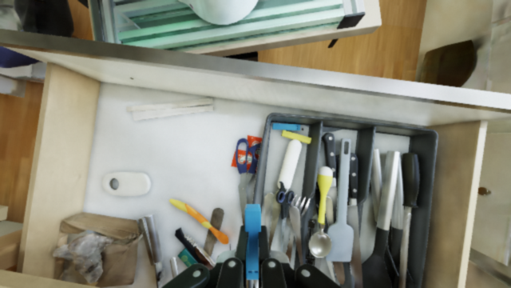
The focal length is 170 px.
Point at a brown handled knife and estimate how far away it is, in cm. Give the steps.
Location: (218, 222)
Edge pixels: (214, 227), (219, 208)
Size in the image = √((219 − 214)² + (227 − 208)²) = 20 px
Real size ≈ 4.7 cm
Distance from the camera = focal length × real size ÷ size in the image = 170 × 4.7 ÷ 20 = 40.0 cm
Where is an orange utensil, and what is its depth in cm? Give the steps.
Location: (189, 211)
Edge pixels: (173, 199), (228, 242)
Size in the image = √((228 − 173)² + (242 − 199)²) = 70 px
Real size ≈ 15.7 cm
Distance from the camera = focal length × real size ÷ size in the image = 170 × 15.7 ÷ 70 = 38.1 cm
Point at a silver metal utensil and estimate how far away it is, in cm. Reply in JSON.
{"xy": [152, 226], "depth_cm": 37.0}
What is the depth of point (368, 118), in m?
0.385
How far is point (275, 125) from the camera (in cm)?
37.7
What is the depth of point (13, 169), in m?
1.157
